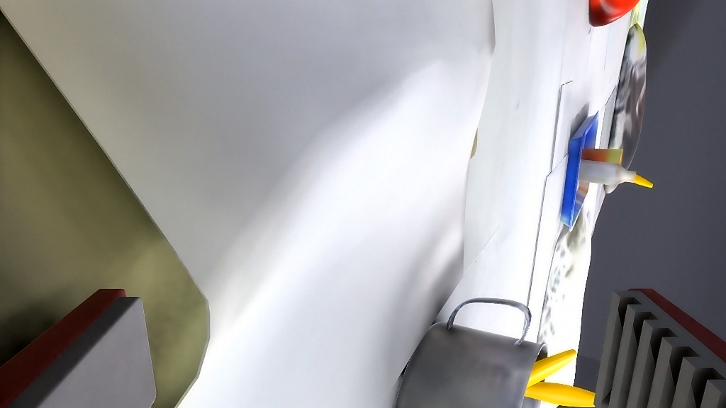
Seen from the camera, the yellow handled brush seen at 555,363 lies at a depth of 41.1 cm.
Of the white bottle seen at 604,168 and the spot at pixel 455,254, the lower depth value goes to the spot at pixel 455,254.
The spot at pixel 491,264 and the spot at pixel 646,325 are 53.4 cm apart.
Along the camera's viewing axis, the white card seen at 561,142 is 86.8 cm out.
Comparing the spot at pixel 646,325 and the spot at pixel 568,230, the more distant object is the spot at pixel 568,230.
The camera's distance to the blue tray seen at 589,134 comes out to 116.0 cm.
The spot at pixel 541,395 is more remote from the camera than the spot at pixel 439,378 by 6.3 cm.
